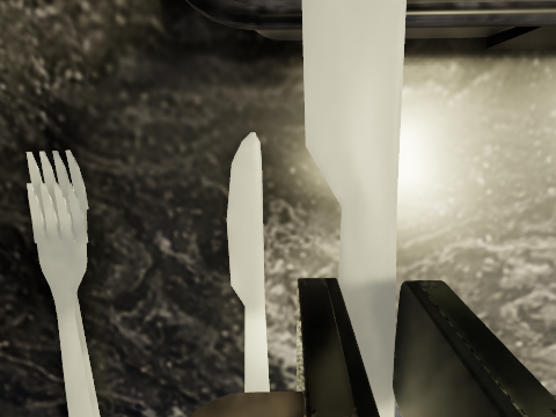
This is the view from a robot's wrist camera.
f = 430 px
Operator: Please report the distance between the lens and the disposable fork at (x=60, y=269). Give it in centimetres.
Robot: 19.0 centimetres.
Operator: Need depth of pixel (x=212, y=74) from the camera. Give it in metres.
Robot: 0.183 metres.
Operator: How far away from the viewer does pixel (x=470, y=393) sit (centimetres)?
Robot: 4.4 centimetres.
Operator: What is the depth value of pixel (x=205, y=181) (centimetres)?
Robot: 19.0 centimetres.
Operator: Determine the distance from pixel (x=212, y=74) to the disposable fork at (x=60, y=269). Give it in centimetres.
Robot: 10.7 centimetres.
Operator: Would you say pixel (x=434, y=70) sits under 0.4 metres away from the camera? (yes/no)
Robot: Yes.
